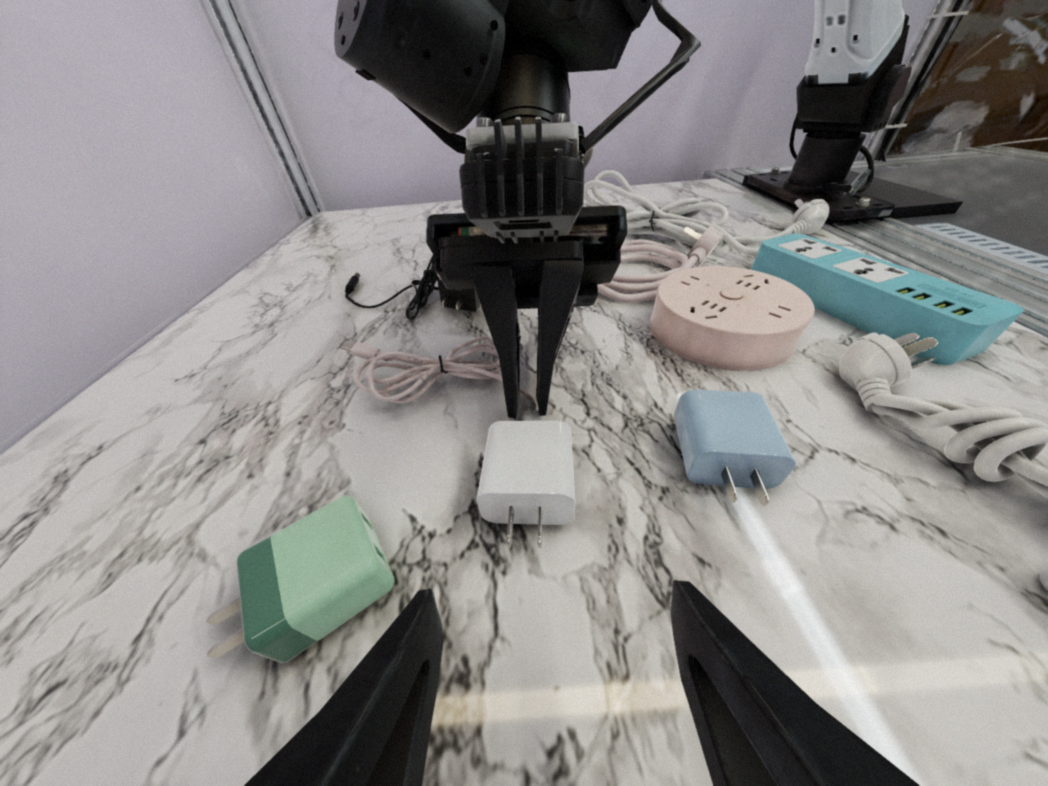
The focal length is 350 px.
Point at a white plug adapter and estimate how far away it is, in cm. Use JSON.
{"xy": [517, 477], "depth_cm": 15.0}
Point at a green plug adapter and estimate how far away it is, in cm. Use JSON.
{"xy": [337, 566], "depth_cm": 13.0}
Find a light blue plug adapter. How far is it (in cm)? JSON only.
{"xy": [713, 427], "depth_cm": 16.6}
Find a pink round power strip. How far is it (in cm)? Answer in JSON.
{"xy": [688, 312], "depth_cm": 23.8}
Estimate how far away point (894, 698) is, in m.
0.113
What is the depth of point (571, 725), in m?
0.114
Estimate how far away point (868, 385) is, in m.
0.200
